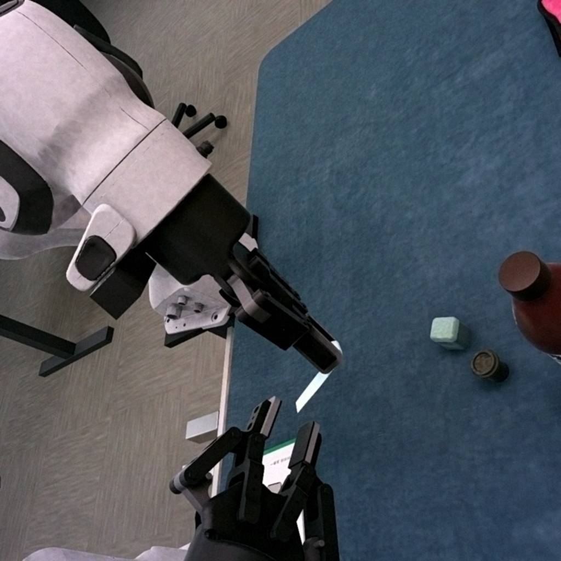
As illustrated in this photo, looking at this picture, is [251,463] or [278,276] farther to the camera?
[278,276]

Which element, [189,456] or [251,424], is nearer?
[251,424]

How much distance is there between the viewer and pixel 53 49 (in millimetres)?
418

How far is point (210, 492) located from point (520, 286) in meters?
1.751

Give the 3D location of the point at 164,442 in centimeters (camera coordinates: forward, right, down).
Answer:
(228.7, -40.8, 57.0)

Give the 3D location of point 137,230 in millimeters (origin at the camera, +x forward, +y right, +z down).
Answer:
(447, -98, -34)

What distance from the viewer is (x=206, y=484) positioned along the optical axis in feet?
1.464

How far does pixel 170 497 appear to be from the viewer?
2.137 metres

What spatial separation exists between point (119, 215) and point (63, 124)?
0.068 meters

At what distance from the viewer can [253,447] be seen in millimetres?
473

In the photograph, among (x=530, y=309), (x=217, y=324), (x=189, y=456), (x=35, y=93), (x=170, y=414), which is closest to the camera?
(x=35, y=93)

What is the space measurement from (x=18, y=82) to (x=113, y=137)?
0.218ft

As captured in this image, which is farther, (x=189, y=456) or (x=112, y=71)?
(x=189, y=456)

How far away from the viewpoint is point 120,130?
16.97 inches

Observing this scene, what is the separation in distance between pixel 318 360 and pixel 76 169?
0.224m

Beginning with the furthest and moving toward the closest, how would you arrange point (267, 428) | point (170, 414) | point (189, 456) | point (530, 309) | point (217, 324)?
point (170, 414), point (189, 456), point (217, 324), point (267, 428), point (530, 309)

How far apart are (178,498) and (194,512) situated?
10.2 cm

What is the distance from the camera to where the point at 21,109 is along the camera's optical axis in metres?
0.418

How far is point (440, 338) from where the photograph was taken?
2.174ft

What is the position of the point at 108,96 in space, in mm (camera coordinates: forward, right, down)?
(431, -114, -122)

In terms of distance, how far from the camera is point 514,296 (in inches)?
17.09

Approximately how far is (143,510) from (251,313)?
1979mm

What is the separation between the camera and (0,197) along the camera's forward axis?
18.68 inches
